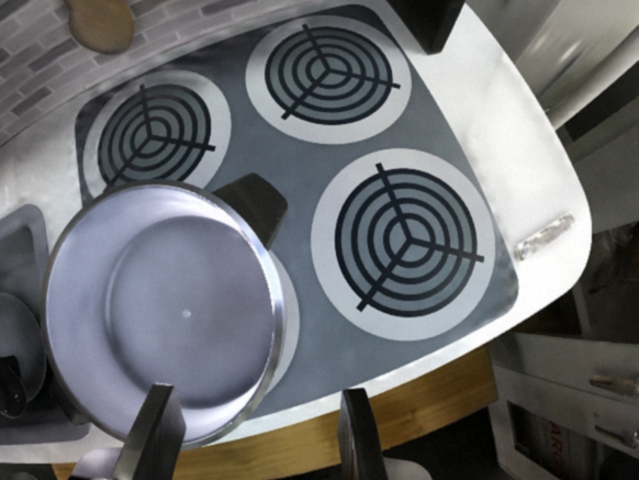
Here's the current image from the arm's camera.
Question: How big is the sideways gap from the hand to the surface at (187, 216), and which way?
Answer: Something like 5.2 cm left.

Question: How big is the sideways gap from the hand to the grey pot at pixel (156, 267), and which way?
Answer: Something like 7.2 cm left.

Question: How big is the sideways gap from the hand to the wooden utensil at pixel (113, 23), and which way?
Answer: Something like 10.9 cm left.

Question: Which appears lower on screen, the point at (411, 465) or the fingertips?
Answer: In the picture, the point at (411, 465) appears lower than the fingertips.

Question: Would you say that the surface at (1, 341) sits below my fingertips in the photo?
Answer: No.

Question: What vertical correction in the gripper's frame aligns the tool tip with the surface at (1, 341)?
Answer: Move the gripper 6.6 cm down.

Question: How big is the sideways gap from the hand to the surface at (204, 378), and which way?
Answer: Something like 4.0 cm left.

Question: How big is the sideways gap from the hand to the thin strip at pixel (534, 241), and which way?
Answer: Something like 16.8 cm right.

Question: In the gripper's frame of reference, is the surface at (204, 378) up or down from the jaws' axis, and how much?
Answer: It's 5.5 cm down.

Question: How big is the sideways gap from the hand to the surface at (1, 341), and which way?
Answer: Something like 22.6 cm left.

